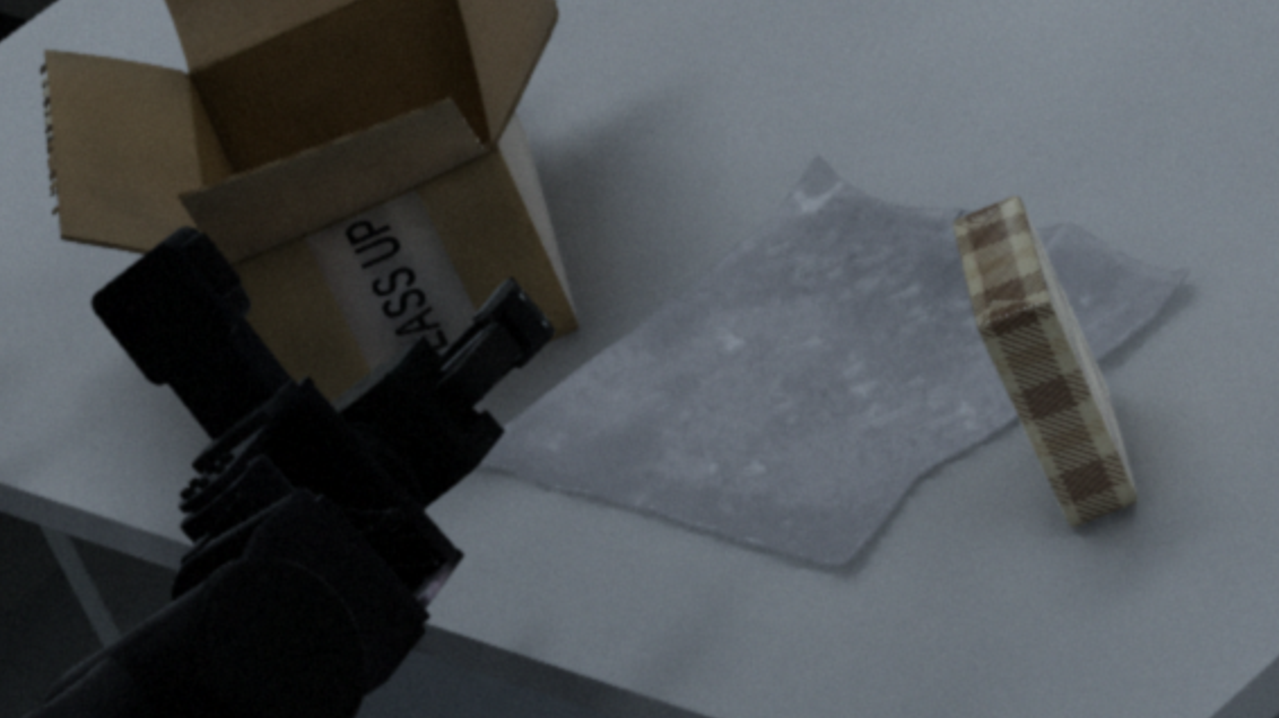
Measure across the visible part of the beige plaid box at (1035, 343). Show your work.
True size ≈ 13.9 cm
Edges: (975, 212), (1112, 512)
Size in the image = √((1112 - 975)² + (512 - 212)²) = 330 px
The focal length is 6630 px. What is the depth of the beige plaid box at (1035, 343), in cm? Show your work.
Distance from the camera = focal length × true size / size in the image = 6630 × 13.9 / 330 = 279.3 cm
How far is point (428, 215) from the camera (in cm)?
299.3
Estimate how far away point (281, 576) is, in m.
2.49
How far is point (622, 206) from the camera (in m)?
3.12
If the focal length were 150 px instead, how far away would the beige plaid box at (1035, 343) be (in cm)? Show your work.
Distance from the camera = focal length × true size / size in the image = 150 × 13.9 / 330 = 6.3 cm
